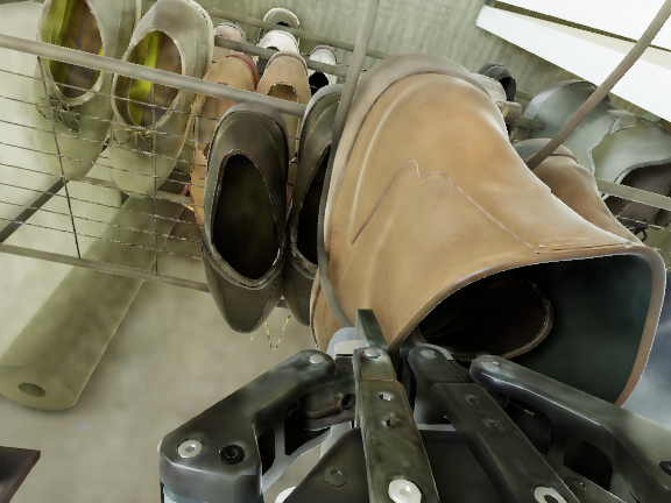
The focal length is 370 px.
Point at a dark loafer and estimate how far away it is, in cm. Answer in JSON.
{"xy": [254, 235], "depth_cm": 42.7}
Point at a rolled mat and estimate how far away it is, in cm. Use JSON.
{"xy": [47, 381], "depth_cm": 53.8}
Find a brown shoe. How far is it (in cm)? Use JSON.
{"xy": [419, 175], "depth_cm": 15.2}
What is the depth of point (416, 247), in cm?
13.5
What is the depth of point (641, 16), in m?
0.337
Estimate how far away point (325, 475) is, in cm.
7.7
